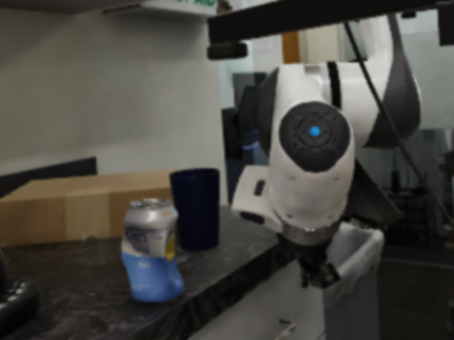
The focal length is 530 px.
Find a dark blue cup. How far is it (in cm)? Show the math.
Pixel: (201, 191)
Opposite edges: (194, 168), (194, 251)
Apparent size = 251 - 168 = 83 px
Actual size ≈ 13.6 cm
Depth = focal length · actual size / apparent size = 530 · 13.6 / 83 = 86.8 cm
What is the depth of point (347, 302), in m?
1.173
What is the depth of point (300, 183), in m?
0.504
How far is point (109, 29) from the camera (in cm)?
140.3
